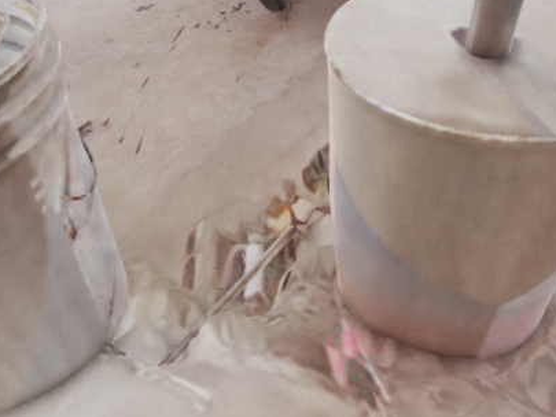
Subtracting the depth of the point at [508, 48] from that of the point at [19, 303] gives 9.2 cm.
As the crow flies, the point at [348, 25] to the point at [30, 128] is 28.9 cm.
The image puts the point at [30, 128] at a depth of 47.3 cm.
The distance from the camera to the point at [391, 173] is 43.7 cm.
As the crow flies, the point at [361, 36] to the point at [411, 216] is 15.6 cm.
